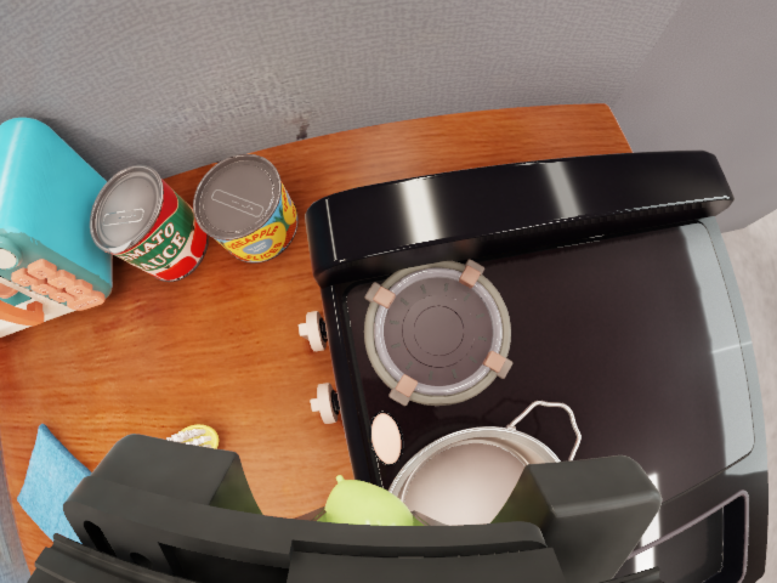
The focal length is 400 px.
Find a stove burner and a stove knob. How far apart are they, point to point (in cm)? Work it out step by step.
Stove burner: at (438, 315), depth: about 23.5 cm
Stove knob: at (316, 343), depth: about 25.2 cm
Offset in the image plane: about 7.9 cm
Depth offset = 25.2 - 23.5 = 1.7 cm
Distance = sqrt(offset in the image plane^2 + depth offset^2) = sqrt(7.9^2 + 1.7^2) = 8.1 cm
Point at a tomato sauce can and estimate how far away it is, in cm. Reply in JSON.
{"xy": [171, 219], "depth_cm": 25.1}
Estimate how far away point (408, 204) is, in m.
0.21
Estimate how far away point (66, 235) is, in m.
0.22
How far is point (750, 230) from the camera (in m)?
1.10
